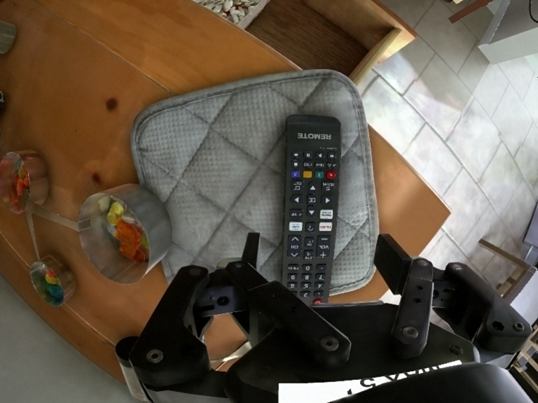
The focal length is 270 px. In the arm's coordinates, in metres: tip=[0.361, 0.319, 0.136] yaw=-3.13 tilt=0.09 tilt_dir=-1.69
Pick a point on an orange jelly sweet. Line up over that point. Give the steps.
Orange jelly sweet: at (132, 236)
Going straight down, the gripper lands at: (309, 222)
Error right in the image ≈ -0.162 m
Error up in the image ≈ -0.025 m
Image right, in the arm's axes = (cos(yaw), sin(yaw)) = (cos(-3.13), sin(-3.13)) = (-1.000, -0.012)
Image up, in the arm's axes = (-sin(yaw), cos(yaw)) = (0.012, -1.000)
Move = error right × image right + error up × image up = -0.162 × (-1.000, -0.012) + (-0.025) × (0.012, -1.000) = (0.162, 0.027) m
Goal = tip + move = (0.361, 0.319) + (0.162, 0.027) = (0.523, 0.346) m
Distance to move = √(0.162² + 0.027²) = 0.164 m
Lined up already (within 0.02 m)? 0.164 ≥ 0.02, so no
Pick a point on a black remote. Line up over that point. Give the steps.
Black remote: at (306, 278)
Going straight down, the gripper lands at: (309, 222)
Error right in the image ≈ 0.000 m
Error up in the image ≈ -0.050 m
Image right, in the arm's axes = (cos(yaw), sin(yaw)) = (cos(-3.13), sin(-3.13)) = (-1.000, -0.012)
Image up, in the arm's axes = (-sin(yaw), cos(yaw)) = (0.012, -1.000)
Move = error right × image right + error up × image up = 0.000 × (-1.000, -0.012) + (-0.050) × (0.012, -1.000) = (-0.001, 0.050) m
Goal = tip + move = (0.361, 0.319) + (-0.001, 0.050) = (0.360, 0.369) m
Distance to move = √((-0.001)² + 0.050²) = 0.050 m
Lined up already (within 0.02 m)? 0.050 ≥ 0.02, so no
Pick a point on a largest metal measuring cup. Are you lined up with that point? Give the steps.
Largest metal measuring cup: at (158, 215)
Going straight down, the gripper lands at: (309, 222)
Error right in the image ≈ -0.125 m
Error up in the image ≈ 0.001 m
Image right, in the arm's axes = (cos(yaw), sin(yaw)) = (cos(-3.13), sin(-3.13)) = (-1.000, -0.012)
Image up, in the arm's axes = (-sin(yaw), cos(yaw)) = (0.012, -1.000)
Move = error right × image right + error up × image up = -0.125 × (-1.000, -0.012) + 0.001 × (0.012, -1.000) = (0.125, 0.001) m
Goal = tip + move = (0.361, 0.319) + (0.125, 0.001) = (0.486, 0.320) m
Distance to move = √(0.125² + 0.001²) = 0.125 m
Lined up (within 0.02 m)? 0.125 ≥ 0.02, so no
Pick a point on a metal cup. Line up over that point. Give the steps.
Metal cup: at (13, 160)
Going straight down, the gripper lands at: (309, 222)
Error right in the image ≈ -0.342 m
Error up in the image ≈ 0.057 m
Image right, in the arm's axes = (cos(yaw), sin(yaw)) = (cos(-3.13), sin(-3.13)) = (-1.000, -0.012)
Image up, in the arm's axes = (-sin(yaw), cos(yaw)) = (0.012, -1.000)
Move = error right × image right + error up × image up = -0.342 × (-1.000, -0.012) + 0.057 × (0.012, -1.000) = (0.343, -0.053) m
Goal = tip + move = (0.361, 0.319) + (0.343, -0.053) = (0.704, 0.266) m
Distance to move = √(0.343² + (-0.053)²) = 0.347 m
Lined up already (within 0.02 m)? 0.347 ≥ 0.02, so no
